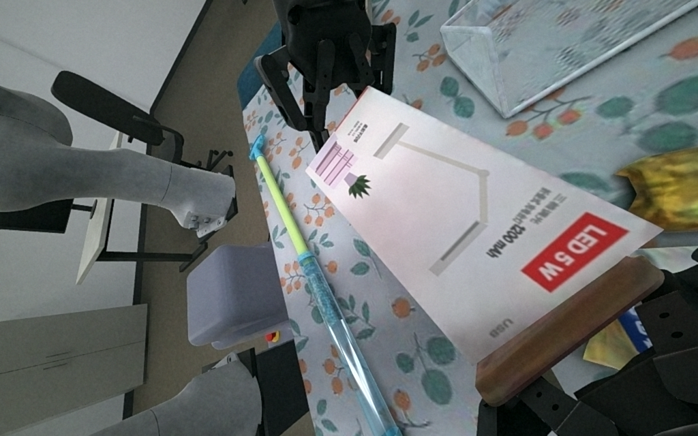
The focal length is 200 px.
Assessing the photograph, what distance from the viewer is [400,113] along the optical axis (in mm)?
164

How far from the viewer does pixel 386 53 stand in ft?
0.654

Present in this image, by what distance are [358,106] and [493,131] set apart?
18.3 centimetres

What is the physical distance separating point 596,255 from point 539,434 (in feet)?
0.277

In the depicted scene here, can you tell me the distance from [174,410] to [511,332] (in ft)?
1.550

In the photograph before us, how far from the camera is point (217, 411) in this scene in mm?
335

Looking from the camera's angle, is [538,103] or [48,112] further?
[48,112]

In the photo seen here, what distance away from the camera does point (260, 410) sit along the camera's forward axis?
371mm

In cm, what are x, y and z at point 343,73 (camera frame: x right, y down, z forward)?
(-0.5, -13.3, 18.6)

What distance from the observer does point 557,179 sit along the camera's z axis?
10.4 centimetres

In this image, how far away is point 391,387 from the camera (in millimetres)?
264

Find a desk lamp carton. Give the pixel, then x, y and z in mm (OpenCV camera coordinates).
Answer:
(525, 288), at (89, 35, 102)

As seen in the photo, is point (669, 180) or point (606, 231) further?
point (669, 180)

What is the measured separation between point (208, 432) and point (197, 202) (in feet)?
1.480

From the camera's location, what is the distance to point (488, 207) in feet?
0.386

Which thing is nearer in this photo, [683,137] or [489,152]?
[489,152]

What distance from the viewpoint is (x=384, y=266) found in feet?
0.979

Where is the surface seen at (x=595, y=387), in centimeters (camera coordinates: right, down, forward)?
(8.7, 6.0, 7.1)
